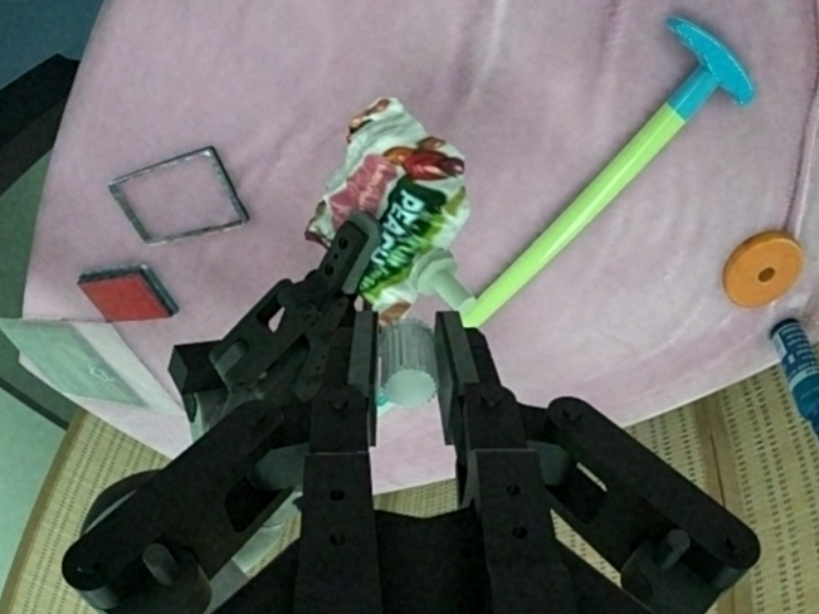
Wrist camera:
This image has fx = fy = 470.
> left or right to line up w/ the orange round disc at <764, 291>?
Right.
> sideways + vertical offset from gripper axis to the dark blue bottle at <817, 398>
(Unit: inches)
15.6 in right, then 5.7 in down.
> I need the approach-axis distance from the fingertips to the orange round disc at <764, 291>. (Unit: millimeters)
Around 172 mm.
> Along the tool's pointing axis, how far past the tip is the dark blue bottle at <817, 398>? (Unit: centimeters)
Around 9.3 cm.
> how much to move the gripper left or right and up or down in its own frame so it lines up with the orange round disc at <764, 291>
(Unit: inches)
13.4 in right, then 2.9 in down.
